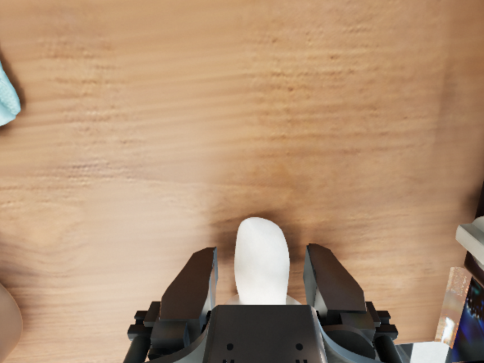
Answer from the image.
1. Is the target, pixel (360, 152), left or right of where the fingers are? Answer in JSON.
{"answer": "right"}
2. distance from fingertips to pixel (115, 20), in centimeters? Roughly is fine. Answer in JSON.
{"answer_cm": 12}
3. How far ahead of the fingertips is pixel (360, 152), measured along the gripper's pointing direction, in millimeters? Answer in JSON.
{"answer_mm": 10}
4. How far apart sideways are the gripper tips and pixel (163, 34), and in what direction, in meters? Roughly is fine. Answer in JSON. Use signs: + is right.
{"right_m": -0.04}
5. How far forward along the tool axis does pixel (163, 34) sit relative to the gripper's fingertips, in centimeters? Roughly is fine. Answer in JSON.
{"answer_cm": 1}
